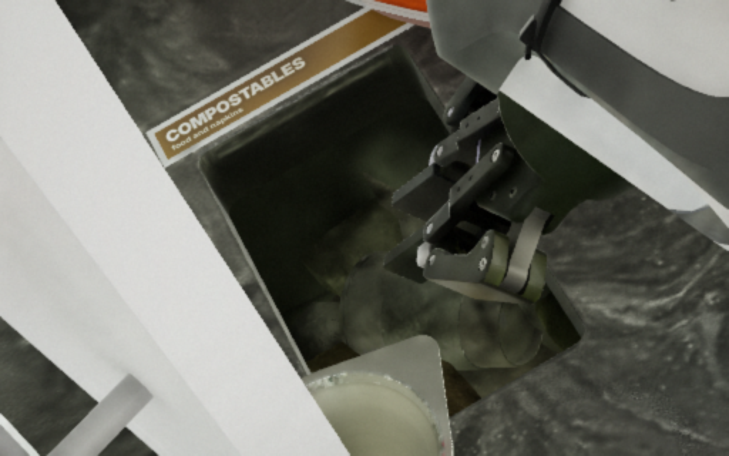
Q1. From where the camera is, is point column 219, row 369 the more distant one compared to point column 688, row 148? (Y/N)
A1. N

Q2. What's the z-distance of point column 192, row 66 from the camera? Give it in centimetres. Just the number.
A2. 122.4

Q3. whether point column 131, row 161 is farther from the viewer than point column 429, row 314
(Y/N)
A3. N

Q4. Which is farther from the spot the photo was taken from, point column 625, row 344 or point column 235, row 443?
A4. point column 625, row 344

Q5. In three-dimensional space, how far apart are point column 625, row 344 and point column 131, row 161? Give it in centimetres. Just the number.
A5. 74.1

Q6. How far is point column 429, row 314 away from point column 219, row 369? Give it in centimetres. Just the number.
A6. 96.9

